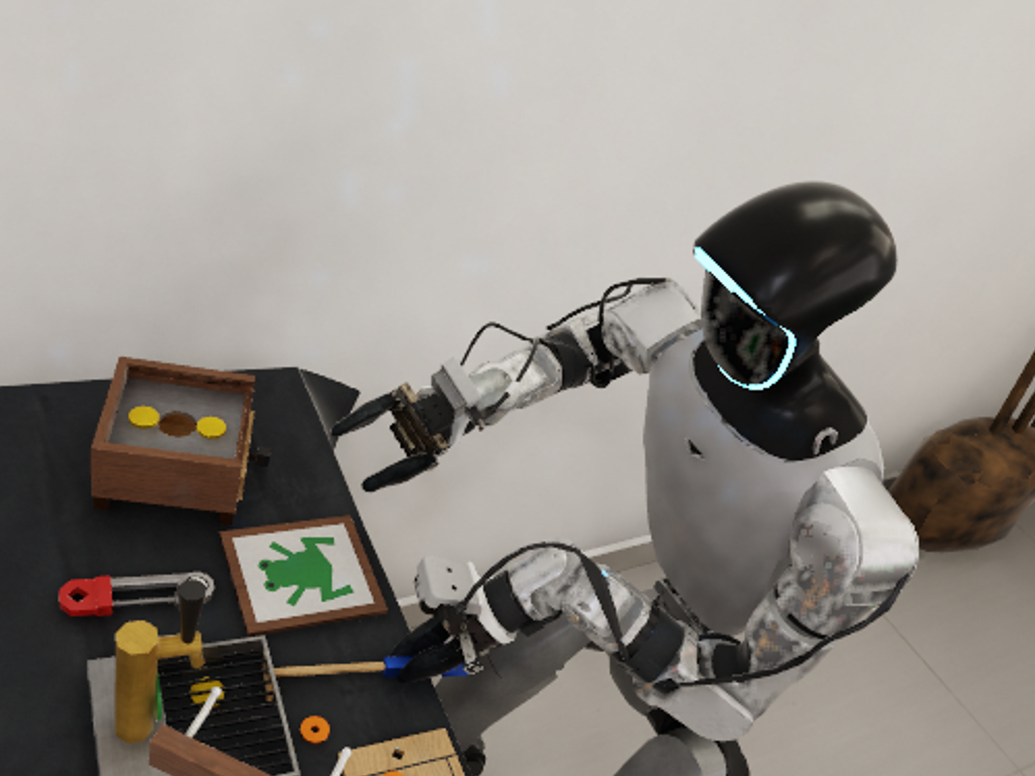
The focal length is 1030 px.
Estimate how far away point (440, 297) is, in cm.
140.9
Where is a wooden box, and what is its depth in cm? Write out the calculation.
Position in the image: (173, 391)
Edge pixels: (95, 430), (269, 455)
Apparent size = √((269 - 95)² + (455 - 430)²) = 176 px
Actual size ≈ 18.0 cm
Depth = focal length × actual size / apparent size = 1030 × 18.0 / 176 = 105.3 cm
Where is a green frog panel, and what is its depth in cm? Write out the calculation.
Position in the image: (283, 596)
Edge pixels: (232, 584), (369, 561)
Apparent size = √((369 - 232)² + (584 - 561)²) = 139 px
Actual size ≈ 14.3 cm
Depth = focal length × actual size / apparent size = 1030 × 14.3 / 139 = 106.0 cm
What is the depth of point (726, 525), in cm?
87.8
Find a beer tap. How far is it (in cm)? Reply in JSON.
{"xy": [131, 718], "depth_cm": 82.5}
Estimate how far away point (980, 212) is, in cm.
187.1
